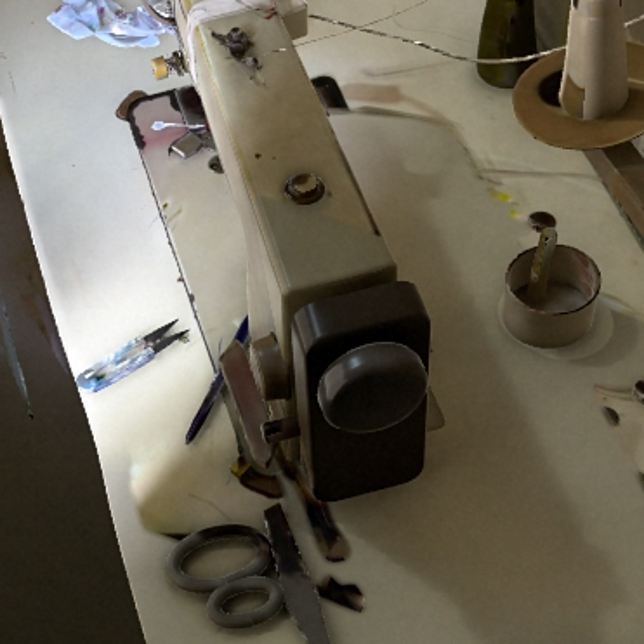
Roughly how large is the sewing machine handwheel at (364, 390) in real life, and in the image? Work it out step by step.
True span ≈ 7.9 cm
Endpoints: (322, 412), (421, 362)
Span in pixels = √((421 − 322)² + (412 − 362)²) = 111 px
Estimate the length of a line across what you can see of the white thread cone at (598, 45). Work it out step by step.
True span ≈ 4.2 cm
Endpoints: (565, 45), (624, 45)
Span in pixels = 624 − 565 = 59 px
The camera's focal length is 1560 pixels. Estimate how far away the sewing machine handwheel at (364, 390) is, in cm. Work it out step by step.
Depth = focal length × true span ÷ span in pixels = 1560 × 7.9 ÷ 111 = 111.0 cm
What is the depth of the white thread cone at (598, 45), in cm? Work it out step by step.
Depth = focal length × true span ÷ span in pixels = 1560 × 4.2 ÷ 59 = 111.1 cm
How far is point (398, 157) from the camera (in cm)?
150.2
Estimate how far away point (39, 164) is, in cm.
152.9
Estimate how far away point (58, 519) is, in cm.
222.3
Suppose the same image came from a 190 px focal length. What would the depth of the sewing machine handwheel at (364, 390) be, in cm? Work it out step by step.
Depth = focal length × true span ÷ span in pixels = 190 × 7.9 ÷ 111 = 13.5 cm
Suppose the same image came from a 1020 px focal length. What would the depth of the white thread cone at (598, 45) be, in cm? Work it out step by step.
Depth = focal length × true span ÷ span in pixels = 1020 × 4.2 ÷ 59 = 72.6 cm
